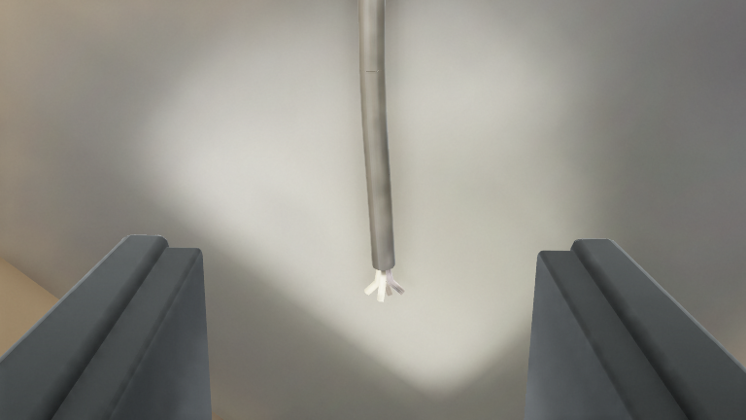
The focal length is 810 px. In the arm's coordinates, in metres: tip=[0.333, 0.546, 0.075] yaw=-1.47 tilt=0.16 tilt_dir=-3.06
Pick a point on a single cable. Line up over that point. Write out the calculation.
Single cable: at (385, 282)
Where the gripper would land: (369, 118)
Error right in the picture ≈ 0.004 m
Error up in the picture ≈ -0.033 m
Picture right, in the arm's axes = (cos(yaw), sin(yaw)) = (cos(-1.47), sin(-1.47)) = (0.101, -0.995)
Picture up, in the arm's axes = (-sin(yaw), cos(yaw)) = (0.995, 0.101)
Move = error right × picture right + error up × picture up = 0.004 × (0.101, -0.995) + (-0.033) × (0.995, 0.101) = (-0.032, -0.007) m
Target = tip + move = (0.333, 0.546) + (-0.032, -0.007) = (0.301, 0.539) m
Length of the move = √((-0.032)² + (-0.007)²) = 0.033 m
Already lined up (within 0.02 m)? 0.033 ≥ 0.02, so no
